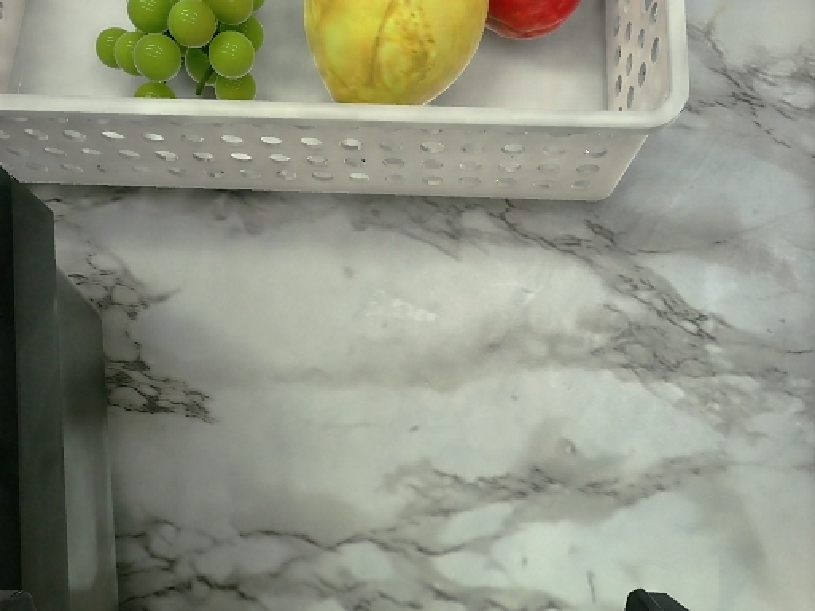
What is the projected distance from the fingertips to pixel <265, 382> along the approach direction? Approx. 6.5 inches
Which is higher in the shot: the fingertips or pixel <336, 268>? Pixel <336, 268>
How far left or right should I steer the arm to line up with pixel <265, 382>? 1.8 inches to the left
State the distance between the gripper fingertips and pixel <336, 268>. Approx. 9.1 inches
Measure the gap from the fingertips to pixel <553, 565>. Approx. 8.1 inches
